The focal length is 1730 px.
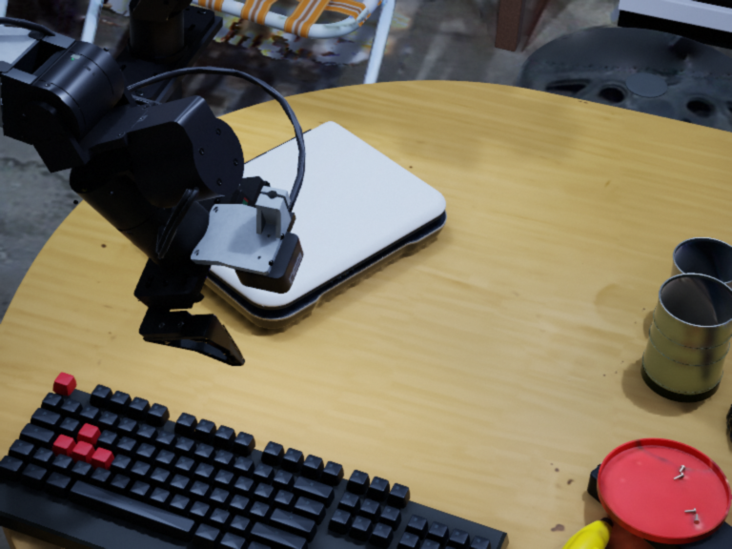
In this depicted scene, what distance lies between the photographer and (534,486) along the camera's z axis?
158.7 centimetres

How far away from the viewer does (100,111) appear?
49.33 inches

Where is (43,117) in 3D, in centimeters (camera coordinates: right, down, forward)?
(-22.9, -11.1, 122.8)

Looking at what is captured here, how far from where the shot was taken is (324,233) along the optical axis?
177.1cm

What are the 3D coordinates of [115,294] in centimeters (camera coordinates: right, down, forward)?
(-25.3, 2.1, 175.1)

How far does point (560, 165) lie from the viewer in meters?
1.95

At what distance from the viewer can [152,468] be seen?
1.54 m

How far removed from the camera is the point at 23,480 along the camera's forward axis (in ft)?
5.00

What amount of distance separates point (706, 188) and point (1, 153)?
5.209 feet

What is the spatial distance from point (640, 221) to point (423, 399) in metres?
0.38

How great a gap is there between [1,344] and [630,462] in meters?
0.62

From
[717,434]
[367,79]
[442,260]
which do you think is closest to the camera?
[717,434]

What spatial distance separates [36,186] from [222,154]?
1.89 metres

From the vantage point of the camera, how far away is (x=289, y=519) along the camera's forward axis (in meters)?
1.49

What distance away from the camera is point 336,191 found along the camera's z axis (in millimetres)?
1826

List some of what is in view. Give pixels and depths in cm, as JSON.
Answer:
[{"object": "folding chair", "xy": [304, 13], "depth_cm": 287.1}, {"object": "open tin can", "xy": [668, 354], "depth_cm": 165.1}, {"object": "red round lid", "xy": [654, 498], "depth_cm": 154.8}]

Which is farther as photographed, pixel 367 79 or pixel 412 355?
pixel 367 79

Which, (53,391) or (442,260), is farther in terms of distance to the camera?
(442,260)
